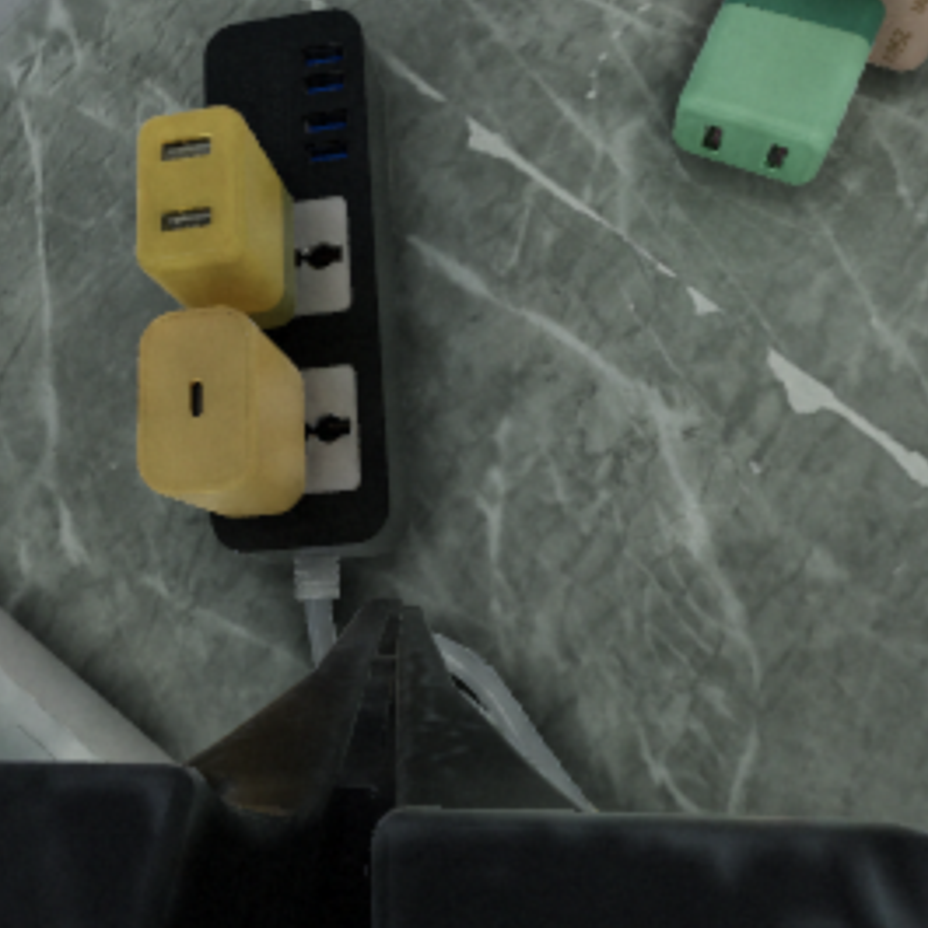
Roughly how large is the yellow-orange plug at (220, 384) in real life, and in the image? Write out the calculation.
True span: about 5.0 cm
Endpoints: (220, 305), (220, 514)
Span in pixels = 514 - 305 = 209 px
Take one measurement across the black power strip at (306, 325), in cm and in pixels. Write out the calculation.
True span: about 17.0 cm
Endpoints: (301, 14), (311, 598)
Span in pixels = sqrt((311 - 301)^2 + (598 - 14)^2) = 584 px
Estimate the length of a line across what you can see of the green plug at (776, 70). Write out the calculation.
True span: about 4.0 cm
Endpoints: (707, 41), (847, 101)
Span in pixels = sqrt((847 - 707)^2 + (101 - 41)^2) = 152 px
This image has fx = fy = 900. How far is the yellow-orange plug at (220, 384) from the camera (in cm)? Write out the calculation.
Depth = focal length * true span / span in pixels = 900 * 5.0 / 209 = 21.5 cm
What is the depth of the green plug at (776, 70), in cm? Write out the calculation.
Depth = focal length * true span / span in pixels = 900 * 4.0 / 152 = 23.7 cm
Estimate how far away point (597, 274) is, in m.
0.27
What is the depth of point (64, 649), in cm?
26.9
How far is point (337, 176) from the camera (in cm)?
25.3
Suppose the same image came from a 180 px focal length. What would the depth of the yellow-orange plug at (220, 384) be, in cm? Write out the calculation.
Depth = focal length * true span / span in pixels = 180 * 5.0 / 209 = 4.3 cm
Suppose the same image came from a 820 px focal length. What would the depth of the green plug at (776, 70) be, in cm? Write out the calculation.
Depth = focal length * true span / span in pixels = 820 * 4.0 / 152 = 21.6 cm
